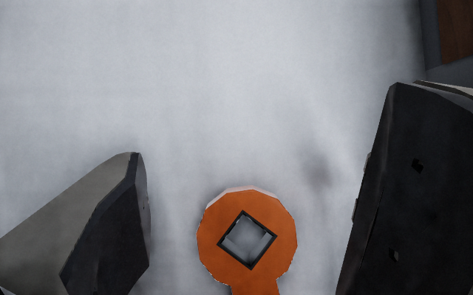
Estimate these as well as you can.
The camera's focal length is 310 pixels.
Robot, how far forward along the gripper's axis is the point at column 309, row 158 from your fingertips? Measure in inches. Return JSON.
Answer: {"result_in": 0.4}
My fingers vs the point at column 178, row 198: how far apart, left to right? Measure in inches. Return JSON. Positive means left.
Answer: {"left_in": 0.7}
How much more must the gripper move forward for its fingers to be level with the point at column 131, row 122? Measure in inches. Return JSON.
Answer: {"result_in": 0.6}
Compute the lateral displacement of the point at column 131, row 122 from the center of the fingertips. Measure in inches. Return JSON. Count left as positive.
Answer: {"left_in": 1.3}
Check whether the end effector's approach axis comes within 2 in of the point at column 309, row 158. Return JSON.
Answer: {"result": true}
